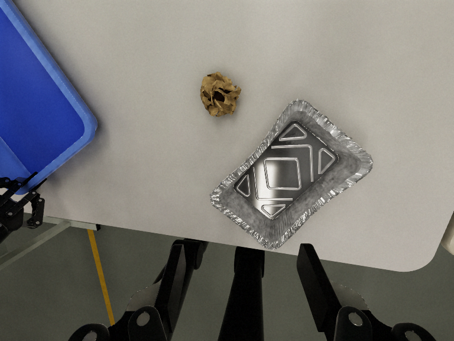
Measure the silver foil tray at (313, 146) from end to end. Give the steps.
Actual size ~ 22.4 cm
Endpoints: (246, 232), (338, 127)
Size in pixels = sqrt((338 - 246)**2 + (232 - 127)**2) = 140 px
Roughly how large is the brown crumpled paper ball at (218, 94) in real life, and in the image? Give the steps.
Actual size ~ 6.3 cm
Endpoints: (212, 115), (224, 76)
Size in pixels = sqrt((224 - 212)**2 + (115 - 76)**2) = 41 px
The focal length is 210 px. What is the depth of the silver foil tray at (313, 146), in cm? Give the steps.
Depth = focal length * actual size / size in pixels = 210 * 22.4 / 140 = 33.6 cm
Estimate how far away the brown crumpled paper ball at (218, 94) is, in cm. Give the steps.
Depth = focal length * actual size / size in pixels = 210 * 6.3 / 41 = 32.3 cm
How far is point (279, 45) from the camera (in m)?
0.319
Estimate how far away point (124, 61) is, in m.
0.373
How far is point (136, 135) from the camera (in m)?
0.414
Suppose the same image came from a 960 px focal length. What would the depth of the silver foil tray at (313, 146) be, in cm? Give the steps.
Depth = focal length * actual size / size in pixels = 960 * 22.4 / 140 = 153.6 cm
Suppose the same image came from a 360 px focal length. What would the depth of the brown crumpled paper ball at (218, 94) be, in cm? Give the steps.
Depth = focal length * actual size / size in pixels = 360 * 6.3 / 41 = 55.3 cm
